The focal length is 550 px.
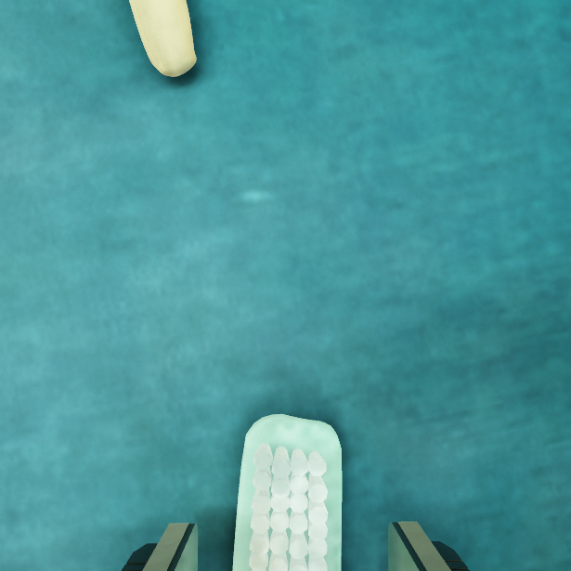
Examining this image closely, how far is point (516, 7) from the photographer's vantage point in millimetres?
166

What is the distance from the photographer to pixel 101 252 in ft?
0.528

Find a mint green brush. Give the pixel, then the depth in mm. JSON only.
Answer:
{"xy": [309, 546], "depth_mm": 139}

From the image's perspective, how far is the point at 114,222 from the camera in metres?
0.162

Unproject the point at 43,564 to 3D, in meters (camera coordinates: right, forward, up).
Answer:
(-0.068, 0.156, -0.079)

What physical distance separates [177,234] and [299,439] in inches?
2.69

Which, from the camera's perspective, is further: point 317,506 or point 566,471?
point 566,471

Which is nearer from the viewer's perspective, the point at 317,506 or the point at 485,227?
the point at 317,506

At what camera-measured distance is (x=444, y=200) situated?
16.3 cm

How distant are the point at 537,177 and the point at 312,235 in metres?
0.069

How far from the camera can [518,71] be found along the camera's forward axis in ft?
0.542

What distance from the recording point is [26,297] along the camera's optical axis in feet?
0.525

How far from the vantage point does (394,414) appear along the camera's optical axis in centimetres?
15.9

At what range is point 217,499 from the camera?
0.157 m

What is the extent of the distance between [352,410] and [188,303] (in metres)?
0.057

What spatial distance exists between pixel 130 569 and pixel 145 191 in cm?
9.9

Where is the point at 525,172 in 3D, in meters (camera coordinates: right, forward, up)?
(0.072, 0.163, 0.034)
